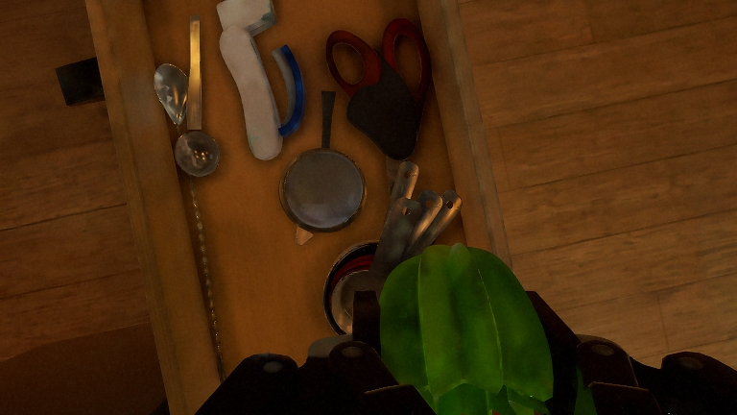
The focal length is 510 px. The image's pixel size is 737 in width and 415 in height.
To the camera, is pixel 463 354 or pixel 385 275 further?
pixel 385 275

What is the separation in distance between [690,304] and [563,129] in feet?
1.523

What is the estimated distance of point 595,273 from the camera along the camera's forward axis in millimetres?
1084

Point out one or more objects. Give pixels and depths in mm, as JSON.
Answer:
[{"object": "scissors", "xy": [368, 110], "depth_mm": 439}, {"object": "bar spoon", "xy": [167, 83], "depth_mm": 446}, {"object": "strainer", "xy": [335, 195], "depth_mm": 431}, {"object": "measuring spoons", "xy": [201, 162], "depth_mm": 451}]

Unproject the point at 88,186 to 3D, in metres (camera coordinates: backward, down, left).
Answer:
(-1.044, -0.042, 0.575)

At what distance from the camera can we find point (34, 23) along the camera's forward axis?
1.041 meters

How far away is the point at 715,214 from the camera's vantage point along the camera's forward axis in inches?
43.09

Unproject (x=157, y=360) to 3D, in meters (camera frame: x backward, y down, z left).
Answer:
(-0.590, 0.178, 0.245)

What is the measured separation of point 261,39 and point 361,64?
3.64 inches

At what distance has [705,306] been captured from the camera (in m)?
1.093

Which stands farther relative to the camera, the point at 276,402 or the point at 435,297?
the point at 435,297

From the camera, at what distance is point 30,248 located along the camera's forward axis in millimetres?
1038

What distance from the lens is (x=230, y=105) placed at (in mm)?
456

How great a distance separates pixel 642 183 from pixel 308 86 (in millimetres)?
901

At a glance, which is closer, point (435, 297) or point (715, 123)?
point (435, 297)

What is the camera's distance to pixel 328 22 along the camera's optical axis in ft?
1.509

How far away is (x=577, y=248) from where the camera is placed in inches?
42.61

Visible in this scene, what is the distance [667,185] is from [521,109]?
35.6 cm
